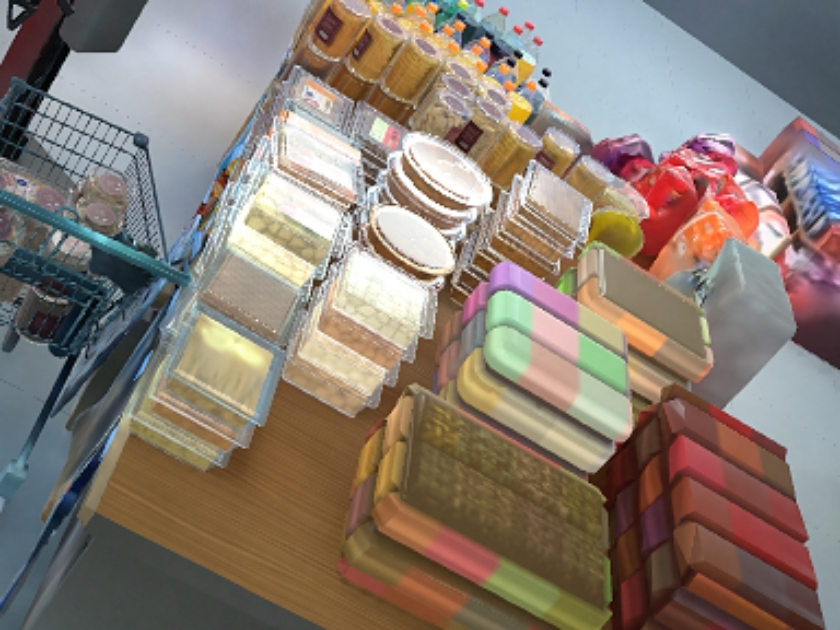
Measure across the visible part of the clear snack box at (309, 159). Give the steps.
Real size ≈ 22.8 cm
Opposite edges: (271, 138), (362, 190)
Size in pixels = √((362 - 271)² + (190 - 138)²) = 105 px
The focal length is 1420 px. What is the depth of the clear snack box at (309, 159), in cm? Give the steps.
Distance from the camera = focal length × real size / size in pixels = 1420 × 22.8 / 105 = 308.3 cm
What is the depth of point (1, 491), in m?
3.296
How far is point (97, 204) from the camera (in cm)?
322.2
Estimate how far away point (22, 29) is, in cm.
387.9
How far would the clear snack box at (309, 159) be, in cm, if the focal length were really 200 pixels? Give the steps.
Distance from the camera = focal length × real size / size in pixels = 200 × 22.8 / 105 = 43.4 cm
